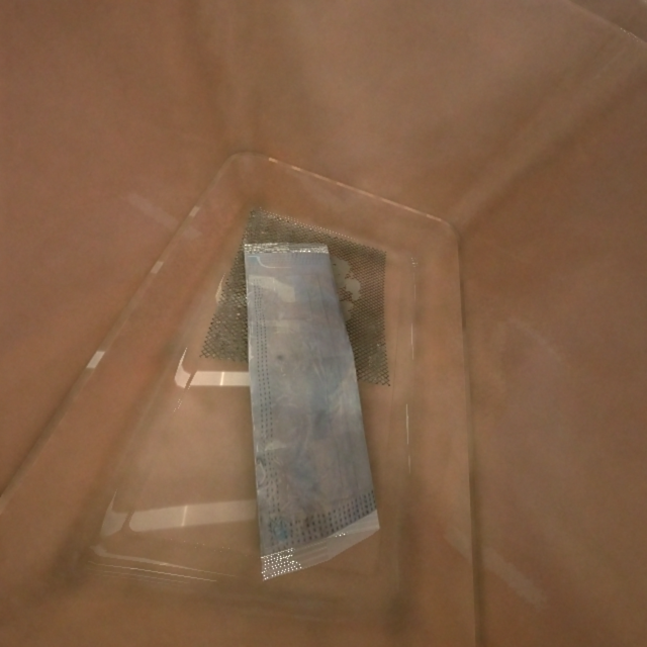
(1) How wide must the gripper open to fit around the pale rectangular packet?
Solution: About 63 millimetres
